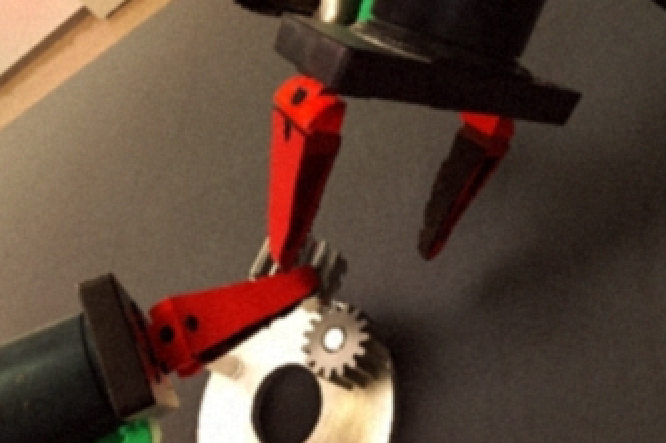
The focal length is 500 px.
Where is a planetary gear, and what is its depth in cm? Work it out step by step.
Position in the image: (353, 364)
Opposite edges: (313, 329), (386, 366)
Size in the image = sqrt((386 - 313)^2 + (366 - 329)^2) = 82 px
Actual size: about 4.4 cm
Depth = focal length * actual size / size in the image = 500 * 4.4 / 82 = 26.8 cm
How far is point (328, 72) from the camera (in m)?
0.15
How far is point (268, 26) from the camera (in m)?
0.55
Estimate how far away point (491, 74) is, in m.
0.17
